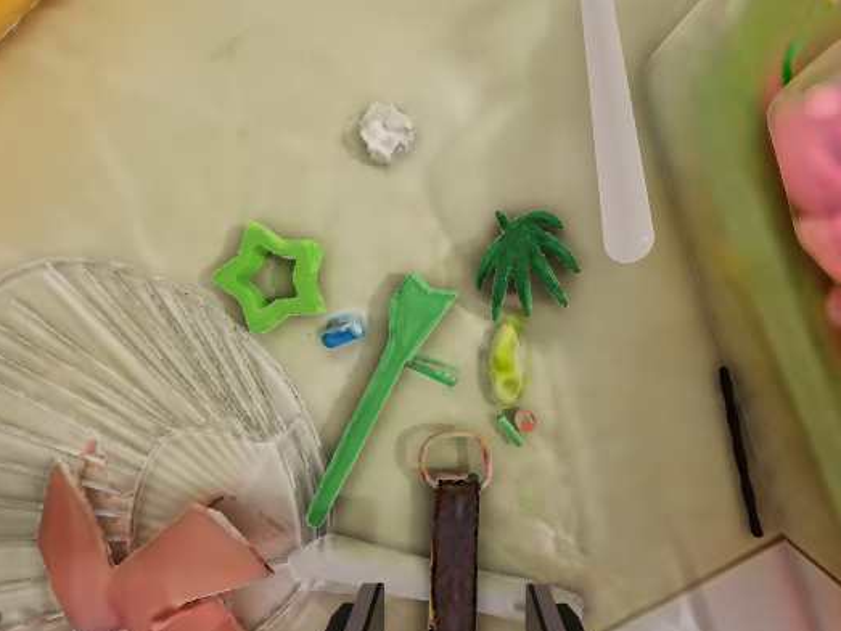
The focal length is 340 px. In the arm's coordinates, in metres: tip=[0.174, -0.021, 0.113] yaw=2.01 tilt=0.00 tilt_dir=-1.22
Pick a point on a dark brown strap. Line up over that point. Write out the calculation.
Dark brown strap: at (455, 511)
Spot straight below the gripper: (455, 537)
Offset right in the picture ≈ 0.000 m
Offset up in the picture ≈ 0.012 m
Picture right, in the arm's axes = (cos(yaw), sin(yaw)) = (cos(2.01), sin(2.01)) = (-0.425, 0.905)
Picture up, in the arm's axes = (-sin(yaw), cos(yaw)) = (-0.905, -0.425)
Move = offset right * picture right + offset up * picture up = 0.000 * (-0.425, 0.905) + 0.012 * (-0.905, -0.425) = (-0.011, -0.005) m
Target = tip + move = (0.174, -0.021) + (-0.011, -0.005) = (0.163, -0.026) m
Length of the move = sqrt((-0.011)^2 + (-0.005)^2) = 0.012 m
Lined up before the move (within 0.02 m)? 0.012 < 0.02, so yes
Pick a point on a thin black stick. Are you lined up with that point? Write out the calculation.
Thin black stick: at (727, 398)
Spot straight below the gripper: (455, 537)
Offset right in the picture ≈ 0.123 m
Offset up in the picture ≈ 0.062 m
Picture right, in the arm's axes = (cos(yaw), sin(yaw)) = (cos(2.01), sin(2.01)) = (-0.425, 0.905)
Picture up, in the arm's axes = (-sin(yaw), cos(yaw)) = (-0.905, -0.425)
Move = offset right * picture right + offset up * picture up = 0.123 * (-0.425, 0.905) + 0.062 * (-0.905, -0.425) = (-0.108, 0.085) m
Target = tip + move = (0.174, -0.021) + (-0.108, 0.085) = (0.066, 0.064) m
Length of the move = sqrt((-0.108)^2 + 0.085^2) = 0.137 m
Lined up (within 0.02 m)? 0.137 >= 0.02, so no
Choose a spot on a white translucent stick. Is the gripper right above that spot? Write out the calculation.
White translucent stick: at (598, 24)
Spot straight below the gripper: (455, 537)
Offset right in the picture ≈ 0.059 m
Offset up in the picture ≈ 0.218 m
Picture right, in the arm's axes = (cos(yaw), sin(yaw)) = (cos(2.01), sin(2.01)) = (-0.425, 0.905)
Picture up, in the arm's axes = (-sin(yaw), cos(yaw)) = (-0.905, -0.425)
Move = offset right * picture right + offset up * picture up = 0.059 * (-0.425, 0.905) + 0.218 * (-0.905, -0.425) = (-0.222, -0.039) m
Target = tip + move = (0.174, -0.021) + (-0.222, -0.039) = (-0.048, -0.060) m
Length of the move = sqrt((-0.222)^2 + (-0.039)^2) = 0.225 m
Lined up (within 0.02 m)? 0.225 >= 0.02, so no
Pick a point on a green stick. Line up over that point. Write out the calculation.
Green stick: at (414, 329)
Spot straight below the gripper: (455, 537)
Offset right in the picture ≈ -0.018 m
Offset up in the picture ≈ 0.094 m
Picture right, in the arm's axes = (cos(yaw), sin(yaw)) = (cos(2.01), sin(2.01)) = (-0.425, 0.905)
Picture up, in the arm's axes = (-sin(yaw), cos(yaw)) = (-0.905, -0.425)
Move = offset right * picture right + offset up * picture up = -0.018 * (-0.425, 0.905) + 0.094 * (-0.905, -0.425) = (-0.077, -0.056) m
Target = tip + move = (0.174, -0.021) + (-0.077, -0.056) = (0.097, -0.077) m
Length of the move = sqrt((-0.077)^2 + (-0.056)^2) = 0.095 m
Lined up before the move (within 0.02 m)? 0.095 >= 0.02, so no
